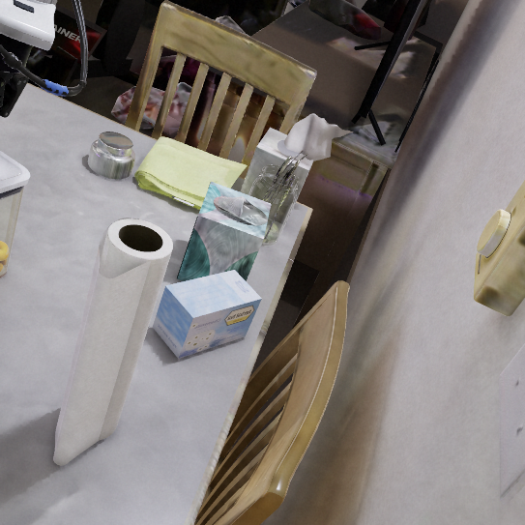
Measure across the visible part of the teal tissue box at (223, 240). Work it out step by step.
Real size: about 10.5 cm
Edge pixels: (192, 229), (257, 253)
Apparent size = sqrt((257 - 192)^2 + (253 - 229)^2) = 69 px
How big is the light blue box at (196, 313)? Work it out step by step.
Real size: about 15.8 cm
Edge pixels: (153, 328), (258, 294)
Apparent size = sqrt((258 - 153)^2 + (328 - 294)^2) = 110 px
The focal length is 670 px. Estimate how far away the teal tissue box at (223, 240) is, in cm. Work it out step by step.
Distance from the camera = focal length * real size / apparent size = 670 * 10.5 / 69 = 102.0 cm
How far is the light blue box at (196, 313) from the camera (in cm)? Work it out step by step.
Distance from the camera = focal length * real size / apparent size = 670 * 15.8 / 110 = 96.2 cm
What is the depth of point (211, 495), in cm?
101.4
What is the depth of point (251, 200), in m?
1.097
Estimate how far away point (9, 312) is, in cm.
89.3
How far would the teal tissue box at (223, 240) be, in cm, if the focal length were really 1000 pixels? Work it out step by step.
Distance from the camera = focal length * real size / apparent size = 1000 * 10.5 / 69 = 152.2 cm
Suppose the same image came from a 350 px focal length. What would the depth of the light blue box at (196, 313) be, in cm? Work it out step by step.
Distance from the camera = focal length * real size / apparent size = 350 * 15.8 / 110 = 50.3 cm
